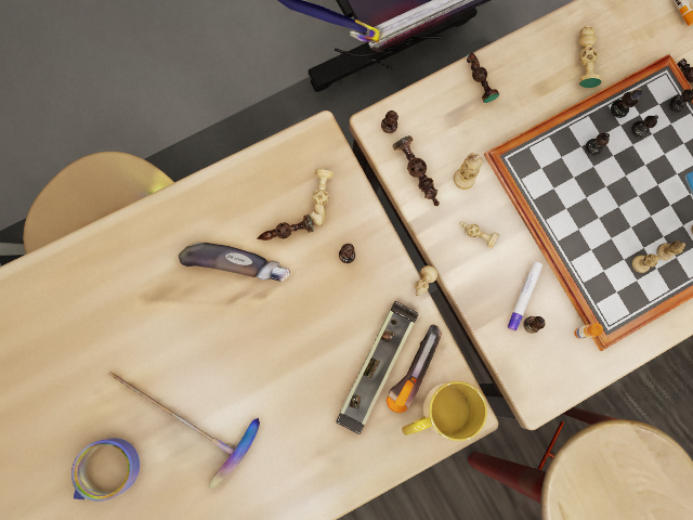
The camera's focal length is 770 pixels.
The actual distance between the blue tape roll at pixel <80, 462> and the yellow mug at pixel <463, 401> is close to 0.59 m.
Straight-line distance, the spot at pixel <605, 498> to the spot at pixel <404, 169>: 0.78 m.
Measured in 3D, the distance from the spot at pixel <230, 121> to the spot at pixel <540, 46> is 1.19 m.
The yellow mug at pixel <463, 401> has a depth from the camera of 1.22 m.
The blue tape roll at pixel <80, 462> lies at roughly 1.15 m from the camera.
